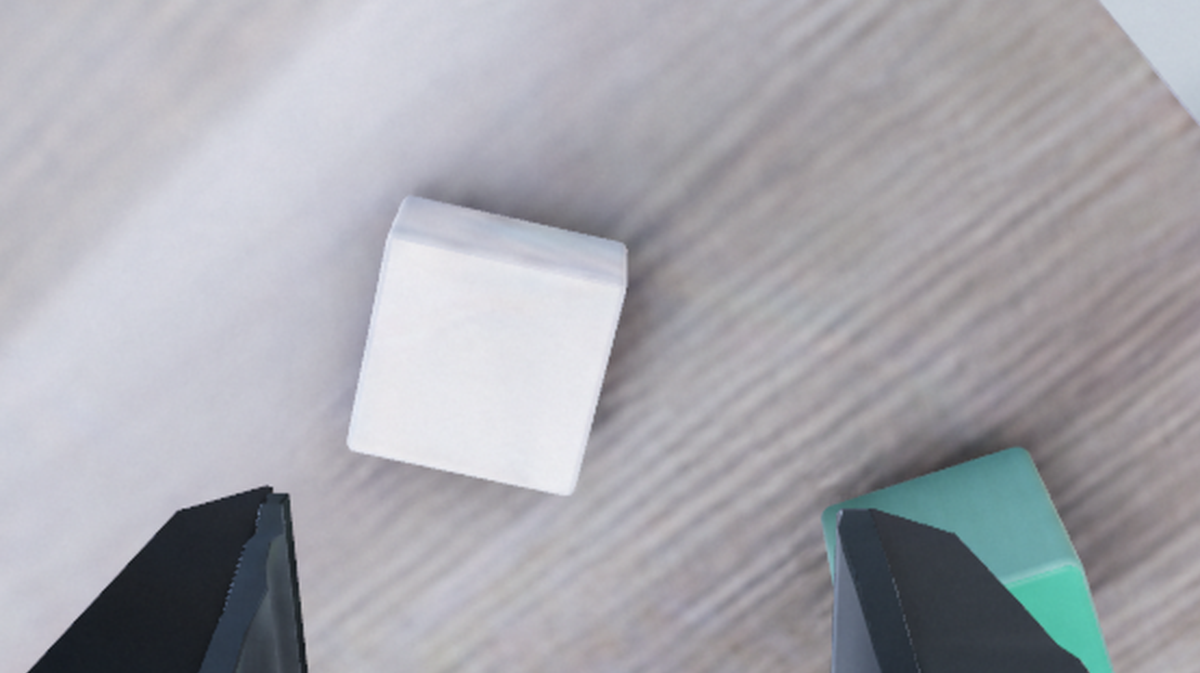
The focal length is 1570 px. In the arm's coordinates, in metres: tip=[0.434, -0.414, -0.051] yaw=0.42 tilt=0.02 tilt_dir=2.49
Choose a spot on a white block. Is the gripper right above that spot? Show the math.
White block: pixel (490, 360)
Where the gripper would land: (578, 412)
Error right in the picture ≈ -0.011 m
Error up in the picture ≈ 0.007 m
Picture right, in the arm's axes = (cos(yaw), sin(yaw)) = (cos(0.42), sin(0.42)) = (0.913, 0.408)
Picture up, in the arm's axes = (-sin(yaw), cos(yaw)) = (-0.408, 0.913)
Move = error right × picture right + error up × picture up = -0.011 × (0.913, 0.408) + 0.007 × (-0.408, 0.913) = (-0.013, 0.002) m
Target = tip + move = (0.434, -0.414) + (-0.013, 0.002) = (0.421, -0.412) m
Distance to move = √((-0.013)² + 0.002²) = 0.013 m
Lined up (within 0.02 m)? 0.013 < 0.02, so yes
